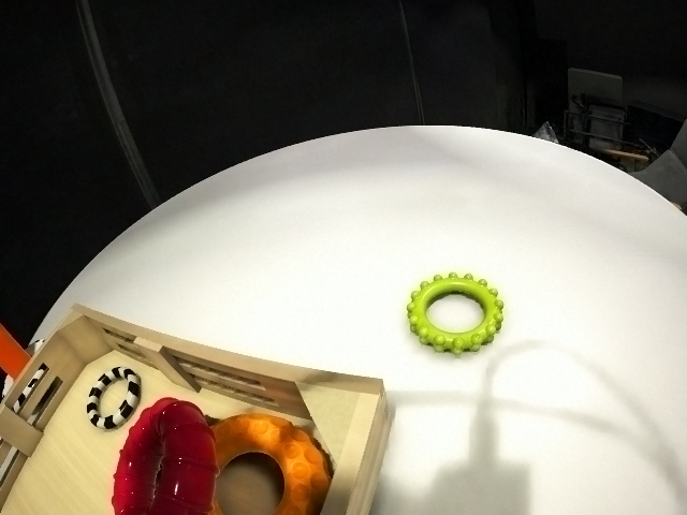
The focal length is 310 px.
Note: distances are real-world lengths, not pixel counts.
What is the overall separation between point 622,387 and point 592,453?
49 millimetres

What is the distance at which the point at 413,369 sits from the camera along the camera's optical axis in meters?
0.18

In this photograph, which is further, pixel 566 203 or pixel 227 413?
pixel 566 203

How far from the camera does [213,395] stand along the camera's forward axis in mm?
186

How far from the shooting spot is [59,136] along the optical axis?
60.1cm

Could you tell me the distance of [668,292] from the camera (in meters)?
0.16

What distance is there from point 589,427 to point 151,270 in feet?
1.48

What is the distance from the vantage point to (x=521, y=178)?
0.34 metres

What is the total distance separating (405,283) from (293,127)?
1.12 meters

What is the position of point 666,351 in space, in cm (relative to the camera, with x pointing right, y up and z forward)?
(22.4, -6.5, 12.5)

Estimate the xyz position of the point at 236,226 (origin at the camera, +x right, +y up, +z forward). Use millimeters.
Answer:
(-138, 39, 384)

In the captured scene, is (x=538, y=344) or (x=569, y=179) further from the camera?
(x=569, y=179)

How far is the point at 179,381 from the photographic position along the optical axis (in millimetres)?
185

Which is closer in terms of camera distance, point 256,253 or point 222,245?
point 256,253

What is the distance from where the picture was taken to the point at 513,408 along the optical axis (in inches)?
5.61

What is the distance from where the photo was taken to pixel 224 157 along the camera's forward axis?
1.03 metres

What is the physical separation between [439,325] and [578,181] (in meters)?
0.30
